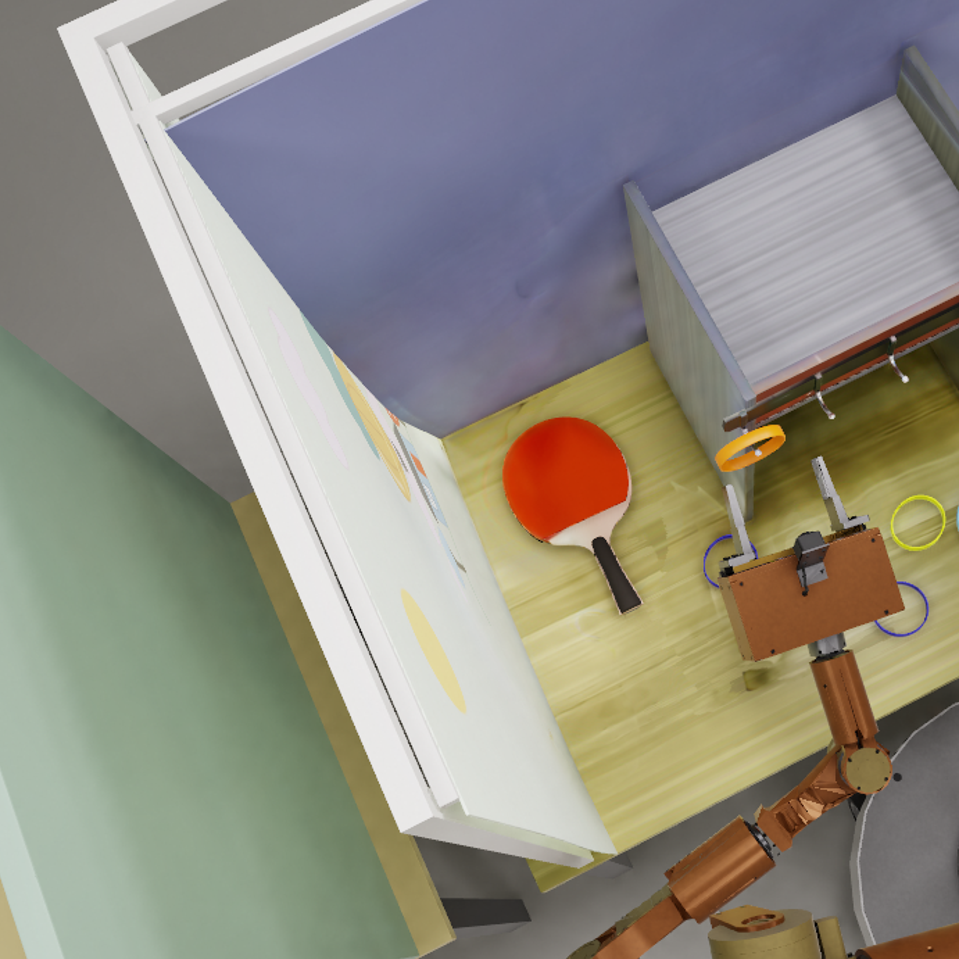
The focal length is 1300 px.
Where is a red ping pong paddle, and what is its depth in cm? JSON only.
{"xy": [546, 493], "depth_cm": 158.9}
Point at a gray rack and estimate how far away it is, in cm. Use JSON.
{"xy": [906, 170], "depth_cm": 133.6}
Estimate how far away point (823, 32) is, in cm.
121.0
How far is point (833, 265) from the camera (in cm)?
131.1
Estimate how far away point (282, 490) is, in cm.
77.2
